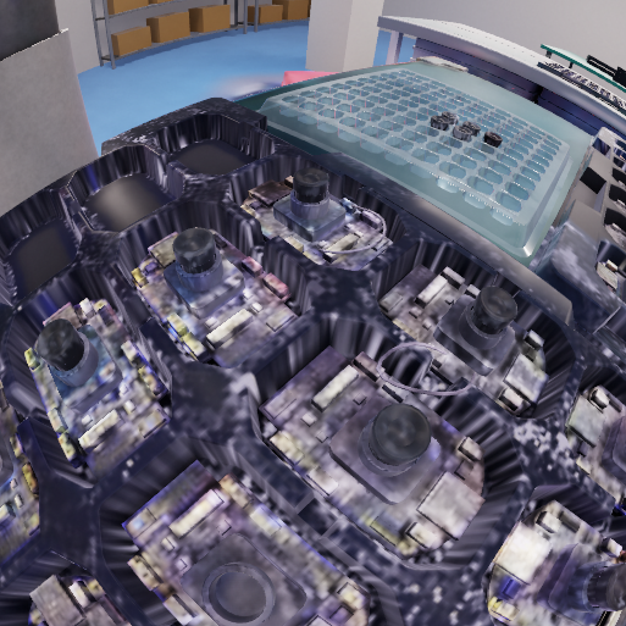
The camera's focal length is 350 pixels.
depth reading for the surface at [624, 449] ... 8.0 cm.
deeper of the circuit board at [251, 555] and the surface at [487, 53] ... The surface at [487, 53].
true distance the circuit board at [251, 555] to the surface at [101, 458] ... 5.2 cm.
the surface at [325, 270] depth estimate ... 11.6 cm.
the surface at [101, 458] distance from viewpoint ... 8.5 cm.
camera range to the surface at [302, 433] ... 9.4 cm.
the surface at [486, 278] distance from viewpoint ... 12.3 cm.
